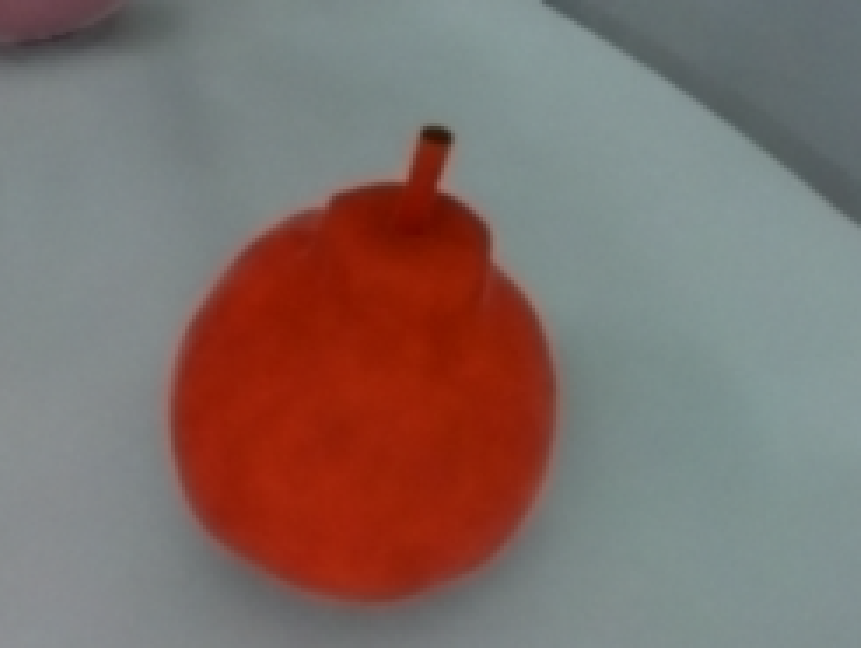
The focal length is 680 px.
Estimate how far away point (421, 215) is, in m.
0.107
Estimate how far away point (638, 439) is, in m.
0.172
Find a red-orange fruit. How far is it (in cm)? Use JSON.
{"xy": [425, 450], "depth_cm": 10.3}
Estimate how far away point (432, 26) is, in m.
0.415
